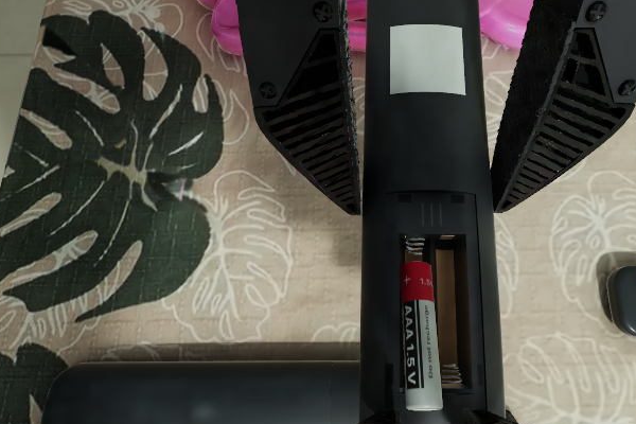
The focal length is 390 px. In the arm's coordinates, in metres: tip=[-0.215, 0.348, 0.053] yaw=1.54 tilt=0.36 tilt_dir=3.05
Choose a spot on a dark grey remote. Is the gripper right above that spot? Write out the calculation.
Dark grey remote: at (99, 413)
Going straight down, the gripper lands at: (428, 417)
Gap right in the image ≈ -0.143 m
Gap up in the image ≈ -0.017 m
Image right, in the arm's axes = (cos(yaw), sin(yaw)) = (cos(1.54), sin(1.54)) = (0.031, 1.000)
Image up, in the arm's axes = (-sin(yaw), cos(yaw)) = (-1.000, 0.031)
Move = gap right × image right + gap up × image up = -0.143 × (0.031, 1.000) + (-0.017) × (-1.000, 0.031) = (0.013, -0.144) m
Target = tip + move = (-0.215, 0.348) + (0.013, -0.144) = (-0.202, 0.204) m
Length of the move = √(0.013² + (-0.144)²) = 0.145 m
Lined up (within 0.02 m)? 0.145 ≥ 0.02, so no
